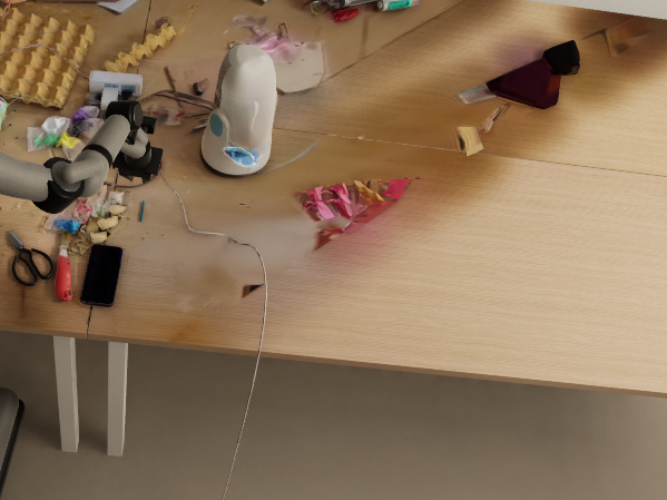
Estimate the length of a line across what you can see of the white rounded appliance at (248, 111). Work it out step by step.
Physical size ≈ 14.8 cm
Endpoints: (212, 106), (275, 115)
Size in the image = √((275 − 212)² + (115 − 106)²) = 64 px
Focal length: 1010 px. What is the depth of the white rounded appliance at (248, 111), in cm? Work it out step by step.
Distance from the camera = focal length × physical size ÷ size in the image = 1010 × 14.8 ÷ 64 = 233.6 cm
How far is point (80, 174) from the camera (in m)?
1.834
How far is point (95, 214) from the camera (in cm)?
233.2
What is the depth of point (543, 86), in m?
2.836
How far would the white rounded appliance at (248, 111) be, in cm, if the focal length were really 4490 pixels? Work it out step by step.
Distance from the camera = focal length × physical size ÷ size in the image = 4490 × 14.8 ÷ 64 = 1038.3 cm
